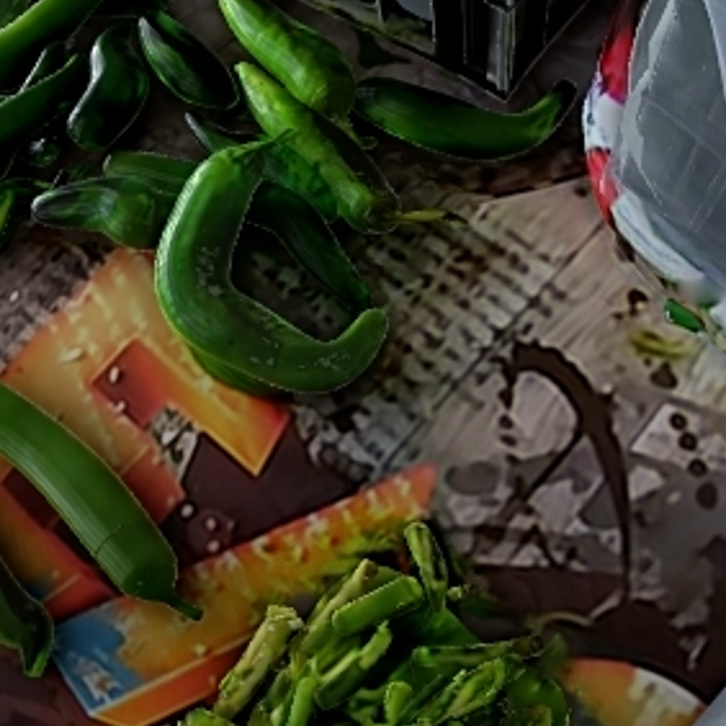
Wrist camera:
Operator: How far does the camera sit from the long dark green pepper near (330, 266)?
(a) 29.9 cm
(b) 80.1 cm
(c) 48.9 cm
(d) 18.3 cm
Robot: a
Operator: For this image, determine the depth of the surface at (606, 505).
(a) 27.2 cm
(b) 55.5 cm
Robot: a
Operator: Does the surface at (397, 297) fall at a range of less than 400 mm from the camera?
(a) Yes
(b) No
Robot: a
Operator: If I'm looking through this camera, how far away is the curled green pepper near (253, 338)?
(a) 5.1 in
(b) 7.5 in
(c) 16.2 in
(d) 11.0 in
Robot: d
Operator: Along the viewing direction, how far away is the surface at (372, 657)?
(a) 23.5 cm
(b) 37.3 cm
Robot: a
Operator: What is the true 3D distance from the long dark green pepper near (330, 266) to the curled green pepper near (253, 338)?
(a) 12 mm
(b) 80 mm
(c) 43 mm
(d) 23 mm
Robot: c
